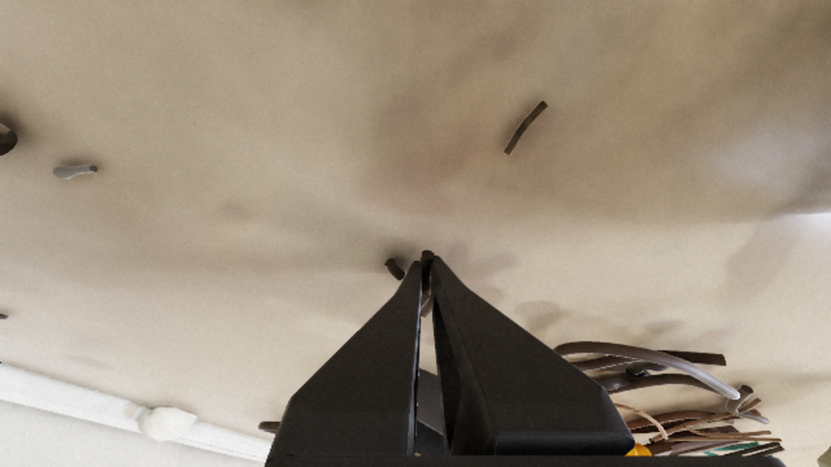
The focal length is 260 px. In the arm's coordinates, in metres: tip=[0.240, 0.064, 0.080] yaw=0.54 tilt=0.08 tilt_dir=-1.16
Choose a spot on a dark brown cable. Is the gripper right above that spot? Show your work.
Dark brown cable: at (612, 357)
Spot straight below the gripper: (425, 260)
Offset right in the picture: about 0.121 m
Offset up in the picture: about -0.081 m
Picture right, in the arm's axes = (cos(yaw), sin(yaw)) = (cos(0.54), sin(0.54)) = (0.858, 0.514)
Picture up, in the arm's axes = (-sin(yaw), cos(yaw)) = (-0.514, 0.858)
Move = offset right * picture right + offset up * picture up = 0.121 * (0.858, 0.514) + (-0.081) * (-0.514, 0.858) = (0.145, -0.007) m
New position = tip + move = (0.240, 0.064) + (0.145, -0.007) = (0.385, 0.057) m
Distance to move = sqrt(0.145^2 + (-0.007)^2) = 0.145 m
Lined up (within 0.02 m)? 0.145 >= 0.02, so no
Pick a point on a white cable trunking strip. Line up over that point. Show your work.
White cable trunking strip: at (61, 391)
Spot straight below the gripper: (425, 260)
Offset right in the picture: about -0.270 m
Offset up in the picture: about -0.128 m
Picture right, in the arm's axes = (cos(yaw), sin(yaw)) = (cos(0.54), sin(0.54)) = (0.858, 0.514)
Picture up, in the arm's axes = (-sin(yaw), cos(yaw)) = (-0.514, 0.858)
Move = offset right * picture right + offset up * picture up = -0.270 * (0.858, 0.514) + (-0.128) * (-0.514, 0.858) = (-0.166, -0.249) m
New position = tip + move = (0.240, 0.064) + (-0.166, -0.249) = (0.074, -0.185) m
Distance to move = sqrt((-0.166)^2 + (-0.249)^2) = 0.299 m
Lined up already (within 0.02 m)? 0.299 >= 0.02, so no
